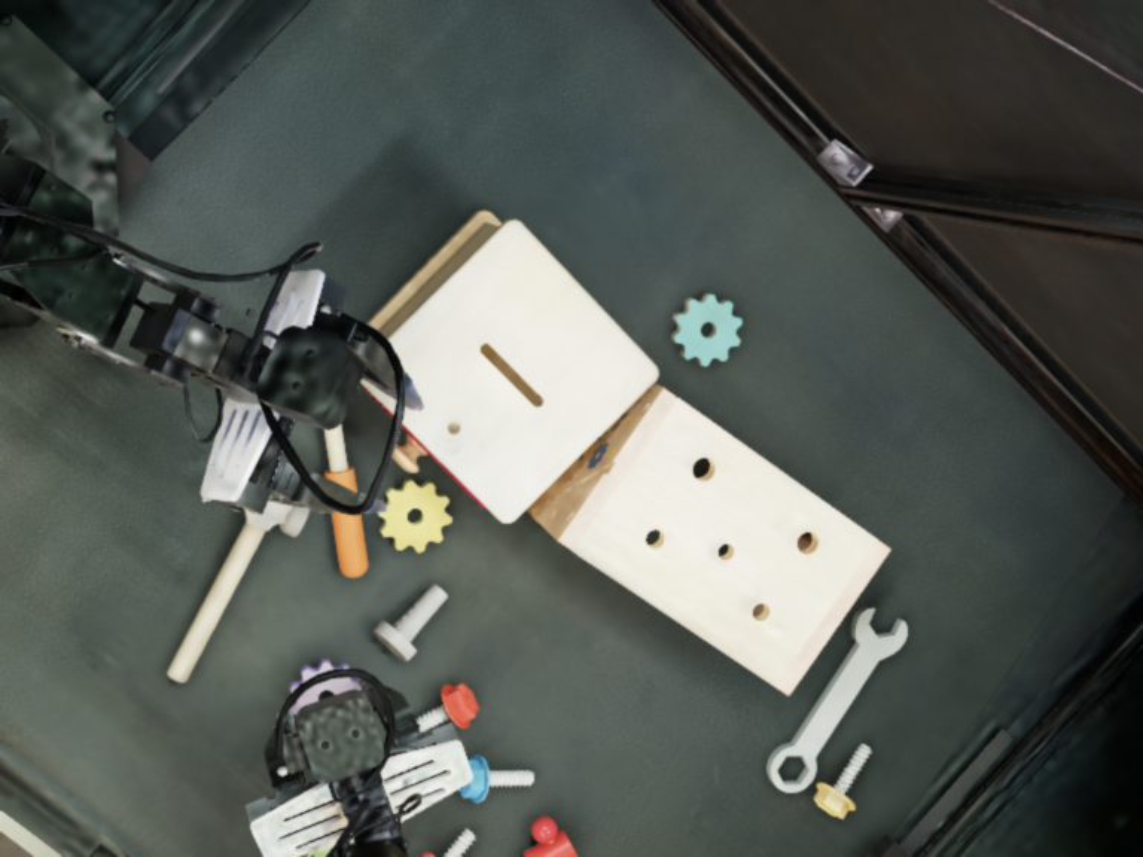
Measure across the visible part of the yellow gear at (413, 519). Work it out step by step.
True size ≈ 4.5 cm
Endpoints: (412, 545), (416, 485)
Apparent size = √((416 − 412)² + (545 − 485)²) = 60 px
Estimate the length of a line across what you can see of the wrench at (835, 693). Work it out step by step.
True size ≈ 14.1 cm
Endpoints: (775, 785), (876, 633)
Apparent size = √((876 − 775)² + (785 − 633)²) = 182 px
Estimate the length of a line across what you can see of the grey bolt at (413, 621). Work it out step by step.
True size ≈ 5.7 cm
Endpoints: (388, 647), (444, 592)
Apparent size = √((444 − 388)² + (647 − 592)²) = 78 px
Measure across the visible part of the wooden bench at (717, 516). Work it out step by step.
True size ≈ 12.6 cm
Endpoints: (655, 606), (760, 456)
Apparent size = √((760 − 655)² + (606 − 456)²) = 183 px
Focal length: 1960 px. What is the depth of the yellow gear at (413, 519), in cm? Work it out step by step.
Depth = focal length × true size / apparent size = 1960 × 4.5 / 60 = 147.0 cm
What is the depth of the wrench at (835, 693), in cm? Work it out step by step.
Depth = focal length × true size / apparent size = 1960 × 14.1 / 182 = 151.8 cm
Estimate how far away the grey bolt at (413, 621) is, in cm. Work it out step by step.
Depth = focal length × true size / apparent size = 1960 × 5.7 / 78 = 143.2 cm
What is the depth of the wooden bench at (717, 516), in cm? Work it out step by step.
Depth = focal length × true size / apparent size = 1960 × 12.6 / 183 = 135.0 cm
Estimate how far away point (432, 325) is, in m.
1.29
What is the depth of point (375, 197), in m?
1.38
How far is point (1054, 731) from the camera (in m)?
1.56
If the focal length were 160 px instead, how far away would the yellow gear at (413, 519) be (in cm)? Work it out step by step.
Depth = focal length × true size / apparent size = 160 × 4.5 / 60 = 12.0 cm
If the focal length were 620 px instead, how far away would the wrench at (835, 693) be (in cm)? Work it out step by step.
Depth = focal length × true size / apparent size = 620 × 14.1 / 182 = 48.0 cm
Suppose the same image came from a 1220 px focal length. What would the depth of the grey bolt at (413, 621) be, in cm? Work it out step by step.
Depth = focal length × true size / apparent size = 1220 × 5.7 / 78 = 89.2 cm
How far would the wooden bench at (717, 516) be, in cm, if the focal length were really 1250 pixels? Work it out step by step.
Depth = focal length × true size / apparent size = 1250 × 12.6 / 183 = 86.1 cm
